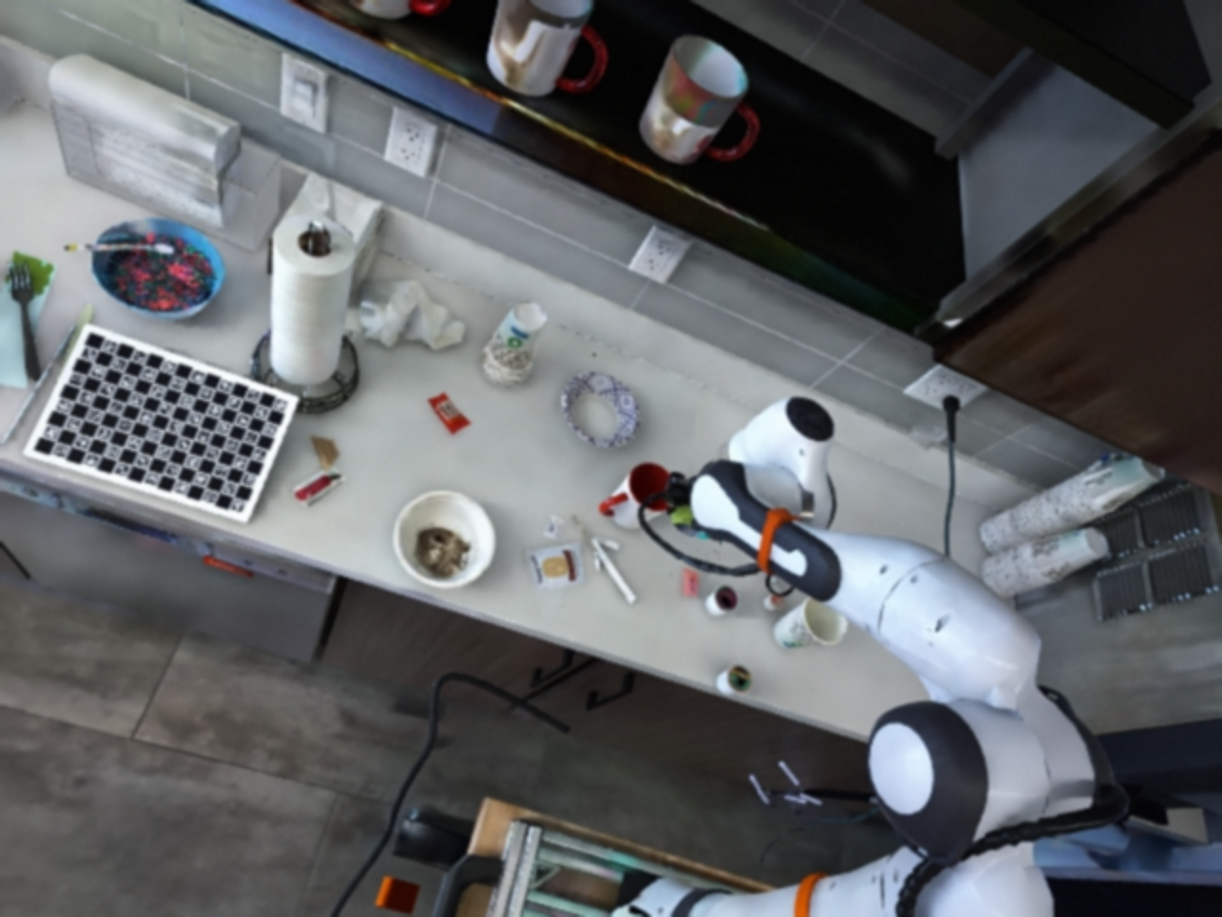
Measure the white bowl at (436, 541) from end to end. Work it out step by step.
Actual size ≈ 15.4 cm
Opposite edges: (393, 539), (494, 539)
Size in pixels = 494 − 393 = 101 px
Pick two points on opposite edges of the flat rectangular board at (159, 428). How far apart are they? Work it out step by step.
Actual size ≈ 19.9 cm
Opposite edges: (139, 488), (184, 357)
Size in pixels = √((184 − 139)² + (488 − 357)²) = 139 px
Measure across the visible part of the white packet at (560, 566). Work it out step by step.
Actual size ≈ 9.3 cm
Opposite edges: (528, 572), (582, 563)
Size in pixels = √((582 − 528)² + (572 − 563)²) = 55 px
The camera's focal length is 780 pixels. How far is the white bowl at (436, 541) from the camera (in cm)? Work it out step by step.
Distance = focal length × actual size / size in pixels = 780 × 15.4 / 101 = 118.9 cm
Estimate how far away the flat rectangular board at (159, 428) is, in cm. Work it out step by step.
Distance = focal length × actual size / size in pixels = 780 × 19.9 / 139 = 111.7 cm
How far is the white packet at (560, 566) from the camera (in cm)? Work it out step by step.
Distance = focal length × actual size / size in pixels = 780 × 9.3 / 55 = 131.9 cm
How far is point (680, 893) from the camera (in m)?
1.05
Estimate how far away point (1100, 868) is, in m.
1.77
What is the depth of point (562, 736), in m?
2.04
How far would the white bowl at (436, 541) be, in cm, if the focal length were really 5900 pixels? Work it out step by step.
Distance = focal length × actual size / size in pixels = 5900 × 15.4 / 101 = 899.6 cm
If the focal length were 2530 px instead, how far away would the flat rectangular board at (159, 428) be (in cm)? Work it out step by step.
Distance = focal length × actual size / size in pixels = 2530 × 19.9 / 139 = 362.2 cm
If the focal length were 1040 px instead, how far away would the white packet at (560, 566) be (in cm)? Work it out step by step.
Distance = focal length × actual size / size in pixels = 1040 × 9.3 / 55 = 175.9 cm
